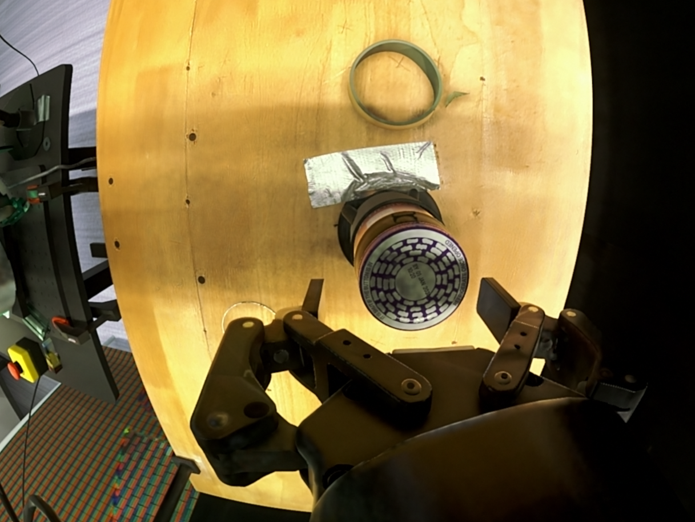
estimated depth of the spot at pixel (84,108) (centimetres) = 101
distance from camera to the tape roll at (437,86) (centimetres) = 24
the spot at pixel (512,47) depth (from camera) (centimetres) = 24
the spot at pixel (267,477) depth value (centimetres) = 45
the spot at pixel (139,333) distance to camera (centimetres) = 36
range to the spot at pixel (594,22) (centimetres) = 40
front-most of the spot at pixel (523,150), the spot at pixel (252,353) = spot at pixel (252,353)
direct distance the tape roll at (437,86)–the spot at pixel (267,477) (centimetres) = 62
